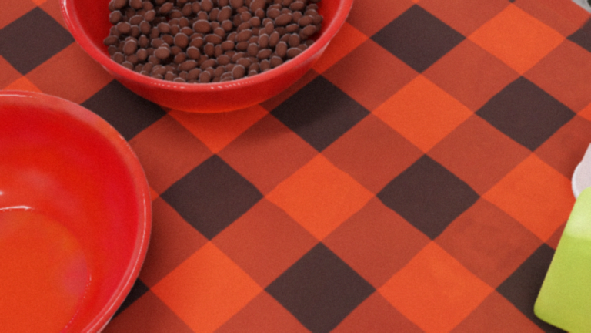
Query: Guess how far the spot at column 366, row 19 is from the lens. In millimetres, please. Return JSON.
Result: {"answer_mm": 603}
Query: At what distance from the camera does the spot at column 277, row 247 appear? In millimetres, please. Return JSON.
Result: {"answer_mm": 516}
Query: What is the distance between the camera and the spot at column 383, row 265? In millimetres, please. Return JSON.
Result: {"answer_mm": 509}
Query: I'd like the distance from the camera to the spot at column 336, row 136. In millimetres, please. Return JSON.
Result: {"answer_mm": 555}
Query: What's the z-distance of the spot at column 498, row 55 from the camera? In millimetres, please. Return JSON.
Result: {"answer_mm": 585}
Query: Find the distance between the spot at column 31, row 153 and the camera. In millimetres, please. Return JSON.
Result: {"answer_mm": 525}
